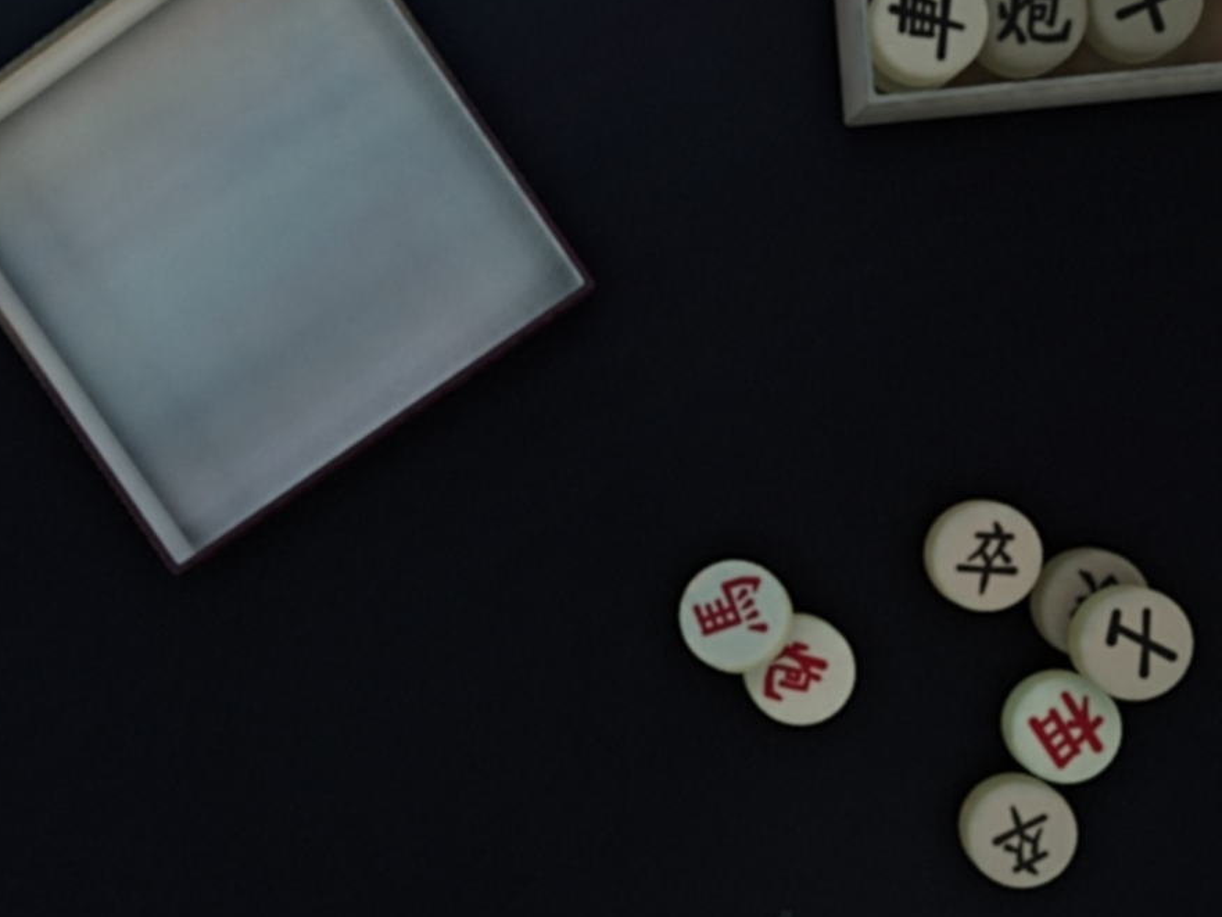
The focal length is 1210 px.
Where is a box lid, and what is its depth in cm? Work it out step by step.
Location: (251, 83)
Edge pixels: (91, 3), (389, 434)
Size in the image = sqrt((389 - 91)^2 + (434 - 3)^2) = 524 px
Actual size: about 12.6 cm
Depth = focal length * actual size / size in the image = 1210 * 12.6 / 524 = 29.1 cm
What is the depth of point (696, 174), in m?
0.30
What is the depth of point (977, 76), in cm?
29.4
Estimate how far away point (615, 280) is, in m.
0.30
